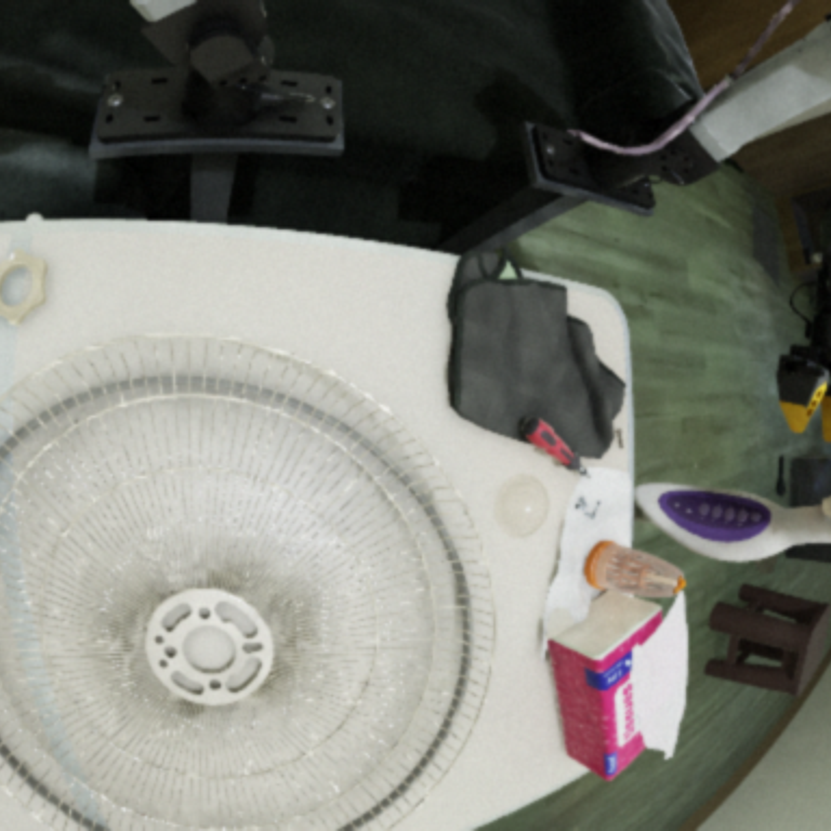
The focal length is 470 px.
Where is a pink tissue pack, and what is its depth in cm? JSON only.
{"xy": [609, 717], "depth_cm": 37.6}
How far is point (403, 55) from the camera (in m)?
0.55
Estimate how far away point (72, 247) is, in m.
0.24
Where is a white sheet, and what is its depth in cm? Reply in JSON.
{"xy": [561, 602], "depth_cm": 44.0}
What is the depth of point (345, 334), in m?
0.35
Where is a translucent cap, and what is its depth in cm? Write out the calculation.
Pixel: (529, 507)
Edge pixels: (522, 474), (522, 538)
Size in the image = 538 - 474 = 64 px
Physical size ≈ 5.7 cm
Depth = focal length × physical size / size in the image = 470 × 5.7 / 64 = 41.9 cm
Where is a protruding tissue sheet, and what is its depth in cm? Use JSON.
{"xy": [665, 667], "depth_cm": 39.0}
